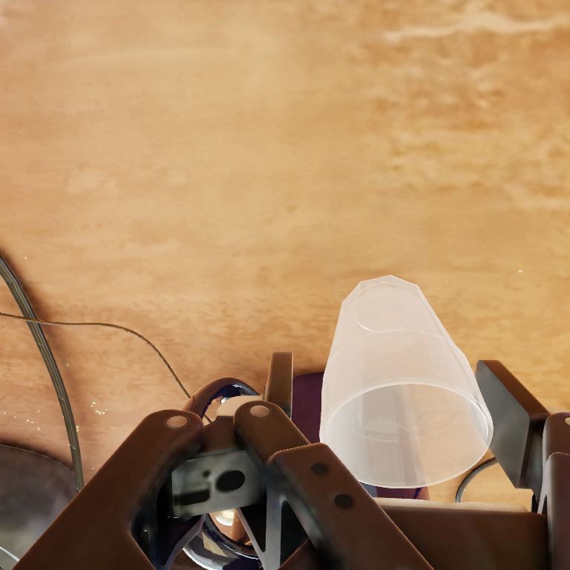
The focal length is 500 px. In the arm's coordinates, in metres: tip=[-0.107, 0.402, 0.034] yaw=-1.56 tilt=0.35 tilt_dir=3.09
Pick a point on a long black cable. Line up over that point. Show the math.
Long black cable: pixel (63, 396)
Going straight down, the gripper lands at: (371, 316)
Gap right in the picture: about -0.133 m
Gap up in the picture: about -0.052 m
Picture right, in the arm's axes = (cos(yaw), sin(yaw)) = (cos(-1.56), sin(-1.56)) = (0.011, -1.000)
Picture up, in the arm's axes = (-sin(yaw), cos(yaw)) = (1.000, 0.011)
Move = gap right * picture right + gap up * picture up = -0.133 * (0.011, -1.000) + (-0.052) * (1.000, 0.011) = (-0.053, 0.132) m
Target = tip + move = (-0.107, 0.402) + (-0.053, 0.132) = (-0.160, 0.534) m
Distance to move = sqrt((-0.053)^2 + 0.132^2) = 0.142 m
Lined up already (within 0.02 m)? 0.142 >= 0.02, so no
